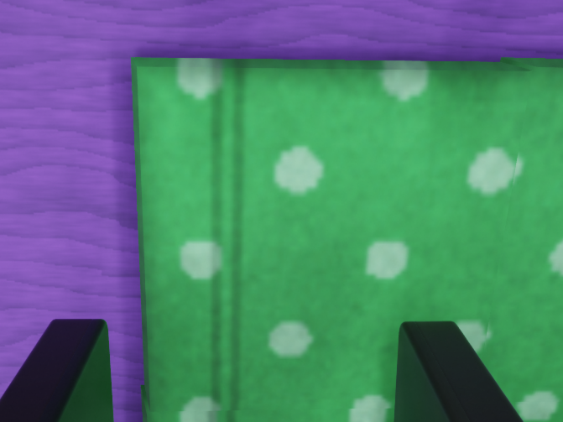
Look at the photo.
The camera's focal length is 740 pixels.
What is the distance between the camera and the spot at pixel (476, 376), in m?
0.080 metres.
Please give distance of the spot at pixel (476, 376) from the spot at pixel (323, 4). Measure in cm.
7.5 centimetres.
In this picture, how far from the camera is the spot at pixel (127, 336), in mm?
152 millimetres.
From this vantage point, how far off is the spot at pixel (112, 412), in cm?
9.7 centimetres.
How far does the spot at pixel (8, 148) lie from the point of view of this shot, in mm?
135 millimetres.
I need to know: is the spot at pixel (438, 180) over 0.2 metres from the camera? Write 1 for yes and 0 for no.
0
